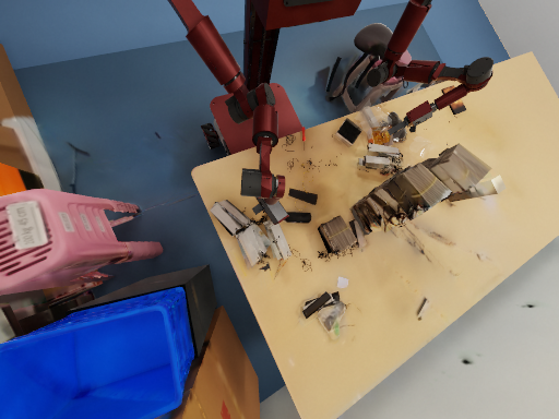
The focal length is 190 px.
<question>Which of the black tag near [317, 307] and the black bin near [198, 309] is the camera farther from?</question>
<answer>The black bin.</answer>
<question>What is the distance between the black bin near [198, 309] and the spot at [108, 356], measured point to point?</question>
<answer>31.5 centimeters.</answer>
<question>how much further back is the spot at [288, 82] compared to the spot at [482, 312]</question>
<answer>53.3 centimeters.</answer>
